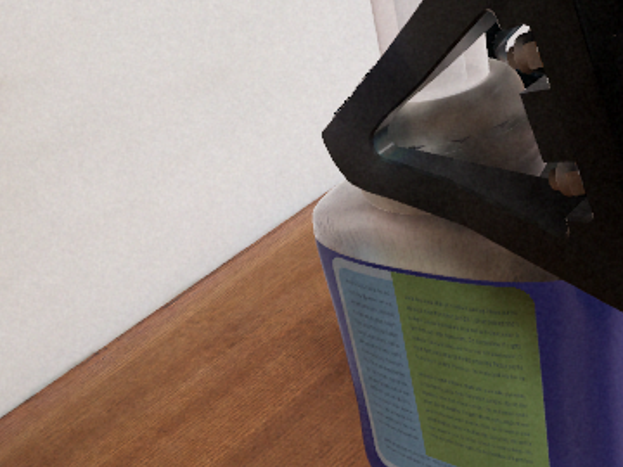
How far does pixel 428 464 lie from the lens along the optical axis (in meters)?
0.22

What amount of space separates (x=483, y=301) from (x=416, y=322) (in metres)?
0.02

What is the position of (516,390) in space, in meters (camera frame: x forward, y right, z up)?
(0.189, 0.049, -0.038)

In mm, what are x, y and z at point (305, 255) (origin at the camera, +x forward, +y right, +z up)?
(521, -5, -15)

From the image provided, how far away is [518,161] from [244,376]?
0.881ft

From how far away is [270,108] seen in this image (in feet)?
1.79

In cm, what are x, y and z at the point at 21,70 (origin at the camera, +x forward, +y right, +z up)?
(40.7, -15.5, 8.8)

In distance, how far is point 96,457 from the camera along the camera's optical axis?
1.241ft

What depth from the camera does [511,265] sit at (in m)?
0.17

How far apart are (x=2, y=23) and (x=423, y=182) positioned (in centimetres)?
31.3

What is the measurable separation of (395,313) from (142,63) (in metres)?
0.32

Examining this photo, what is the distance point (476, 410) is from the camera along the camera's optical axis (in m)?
0.20

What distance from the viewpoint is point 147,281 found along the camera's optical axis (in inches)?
19.31

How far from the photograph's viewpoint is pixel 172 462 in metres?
0.36

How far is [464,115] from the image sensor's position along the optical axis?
0.562 ft

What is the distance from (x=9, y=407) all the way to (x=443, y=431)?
0.31 m

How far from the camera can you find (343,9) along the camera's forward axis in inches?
22.94
